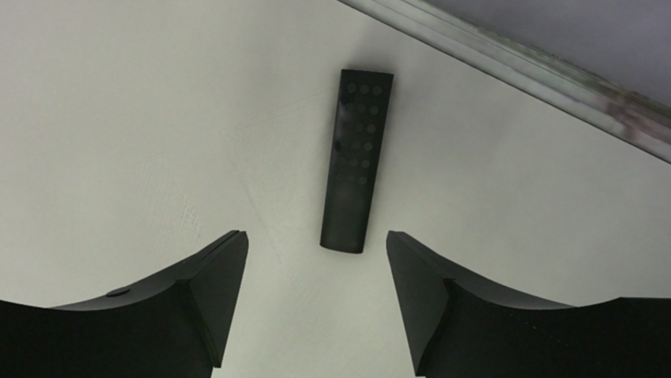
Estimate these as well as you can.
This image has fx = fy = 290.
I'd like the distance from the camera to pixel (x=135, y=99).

~0.256m.

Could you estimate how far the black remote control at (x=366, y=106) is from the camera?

~0.221m.

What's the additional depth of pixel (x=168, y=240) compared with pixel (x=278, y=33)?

~0.066m.

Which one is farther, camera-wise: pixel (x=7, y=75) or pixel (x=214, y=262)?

Pixel (x=7, y=75).

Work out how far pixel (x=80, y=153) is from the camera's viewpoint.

~0.278m.

